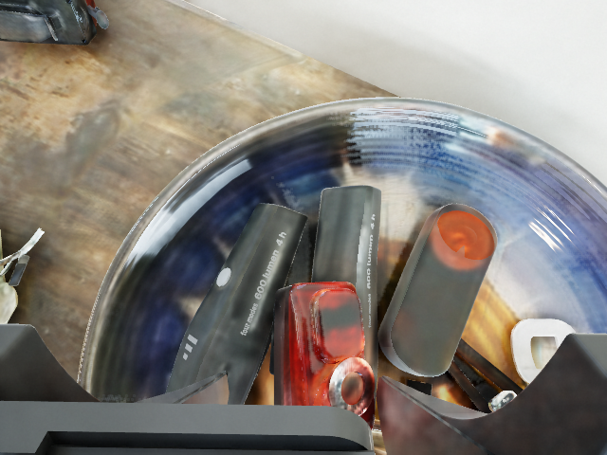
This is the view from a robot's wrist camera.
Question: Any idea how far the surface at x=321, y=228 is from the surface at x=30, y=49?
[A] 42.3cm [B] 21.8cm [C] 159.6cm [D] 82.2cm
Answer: [B] 21.8cm

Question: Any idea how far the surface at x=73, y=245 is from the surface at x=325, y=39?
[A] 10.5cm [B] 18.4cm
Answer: [B] 18.4cm

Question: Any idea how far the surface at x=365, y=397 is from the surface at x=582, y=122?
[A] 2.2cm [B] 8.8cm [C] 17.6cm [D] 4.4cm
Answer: [C] 17.6cm

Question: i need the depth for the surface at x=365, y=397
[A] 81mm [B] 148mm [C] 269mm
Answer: [B] 148mm

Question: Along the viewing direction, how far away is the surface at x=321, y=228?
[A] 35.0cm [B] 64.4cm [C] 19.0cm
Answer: [C] 19.0cm

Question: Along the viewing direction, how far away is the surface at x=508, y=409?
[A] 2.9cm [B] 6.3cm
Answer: [B] 6.3cm

